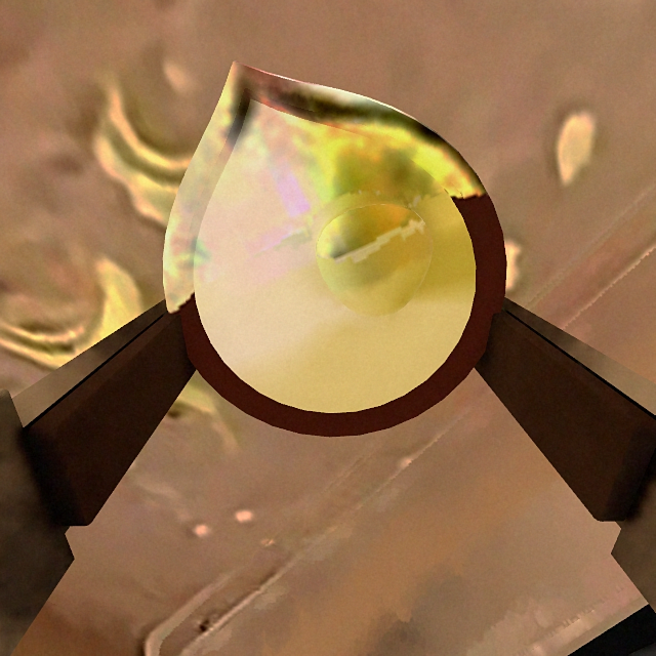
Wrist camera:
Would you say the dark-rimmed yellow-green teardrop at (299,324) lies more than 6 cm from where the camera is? Yes.
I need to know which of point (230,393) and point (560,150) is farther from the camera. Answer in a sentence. Point (560,150), it's more distant.
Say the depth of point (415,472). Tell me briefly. Close to 15.3 cm.
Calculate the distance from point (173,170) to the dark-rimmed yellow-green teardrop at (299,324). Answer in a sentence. That's roughly 6.8 cm.
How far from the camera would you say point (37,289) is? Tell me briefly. About 11.7 cm from the camera.
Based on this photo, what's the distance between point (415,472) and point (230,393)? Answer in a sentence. My estimate is 10.4 cm.
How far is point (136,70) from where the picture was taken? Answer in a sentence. It's 9.9 cm away.
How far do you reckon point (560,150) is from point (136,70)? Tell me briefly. Roughly 12.7 cm.
